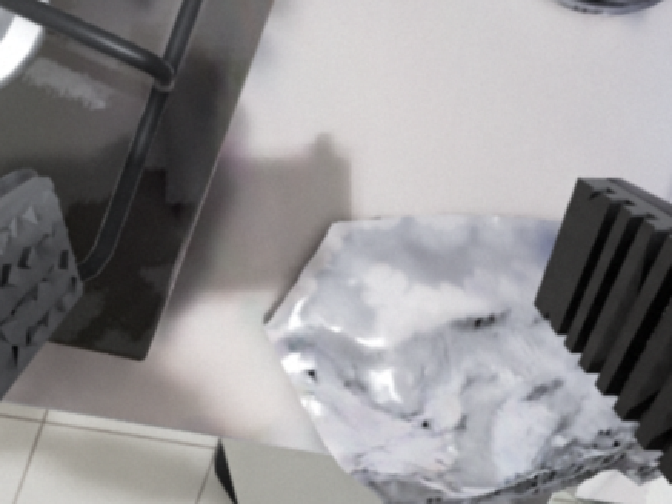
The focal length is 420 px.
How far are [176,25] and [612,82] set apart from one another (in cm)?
28.0

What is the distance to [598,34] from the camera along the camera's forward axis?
283 millimetres

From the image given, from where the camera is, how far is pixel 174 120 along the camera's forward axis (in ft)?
0.571

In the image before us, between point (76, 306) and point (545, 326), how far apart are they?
25.0cm

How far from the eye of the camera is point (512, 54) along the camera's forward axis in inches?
10.16

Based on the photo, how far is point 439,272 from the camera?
0.780 ft

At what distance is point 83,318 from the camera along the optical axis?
172mm

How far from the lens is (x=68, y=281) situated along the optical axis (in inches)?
2.61

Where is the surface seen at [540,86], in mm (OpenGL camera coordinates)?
(122, 104, -271)

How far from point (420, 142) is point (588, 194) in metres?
0.185

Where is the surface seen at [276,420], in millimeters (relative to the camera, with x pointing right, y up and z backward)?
(-36, -91, -232)

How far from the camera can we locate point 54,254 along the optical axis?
0.203 feet

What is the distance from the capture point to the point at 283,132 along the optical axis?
0.682ft

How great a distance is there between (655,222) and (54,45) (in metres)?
0.195

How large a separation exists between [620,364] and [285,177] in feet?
0.570

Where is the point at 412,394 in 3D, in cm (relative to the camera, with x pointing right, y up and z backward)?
(3.6, -7.2, -22.4)

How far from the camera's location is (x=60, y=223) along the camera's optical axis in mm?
62
